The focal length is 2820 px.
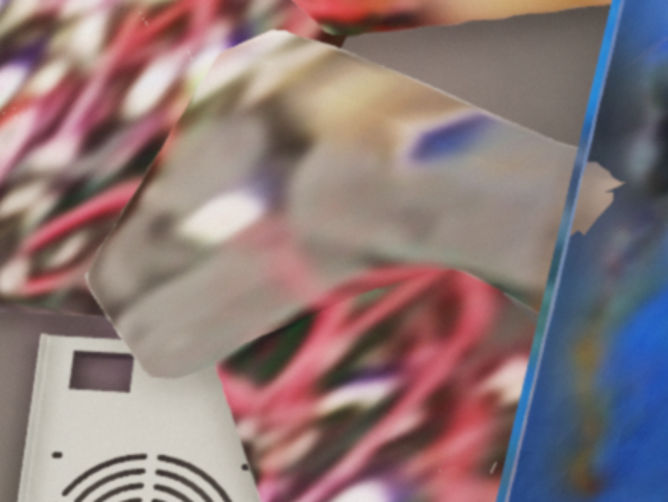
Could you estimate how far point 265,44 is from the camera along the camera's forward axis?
1154mm

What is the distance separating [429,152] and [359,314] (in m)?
0.071

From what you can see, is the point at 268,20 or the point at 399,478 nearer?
the point at 399,478

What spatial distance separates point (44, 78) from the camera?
119.8 centimetres

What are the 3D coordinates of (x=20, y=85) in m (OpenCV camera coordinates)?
(-0.133, -0.070, 1.197)

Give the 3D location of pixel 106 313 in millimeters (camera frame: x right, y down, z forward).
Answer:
(-92, 25, 1139)

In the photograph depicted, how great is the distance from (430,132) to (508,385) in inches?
4.21

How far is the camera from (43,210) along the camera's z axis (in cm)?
118.2

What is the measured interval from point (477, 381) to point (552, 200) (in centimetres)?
7.9

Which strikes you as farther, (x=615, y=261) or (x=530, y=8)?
(x=530, y=8)

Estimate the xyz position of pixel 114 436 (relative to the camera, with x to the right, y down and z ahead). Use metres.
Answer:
(-0.091, 0.076, 1.161)

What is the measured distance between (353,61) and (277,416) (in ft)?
0.491

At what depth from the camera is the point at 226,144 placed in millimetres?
1141

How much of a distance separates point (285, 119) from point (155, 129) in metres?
0.076

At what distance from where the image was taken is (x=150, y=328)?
44.72 inches

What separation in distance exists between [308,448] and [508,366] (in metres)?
0.087

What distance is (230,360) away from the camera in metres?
1.142

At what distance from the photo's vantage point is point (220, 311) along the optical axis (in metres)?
1.138

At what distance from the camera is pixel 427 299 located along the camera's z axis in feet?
3.760

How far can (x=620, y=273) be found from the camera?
1.133 meters
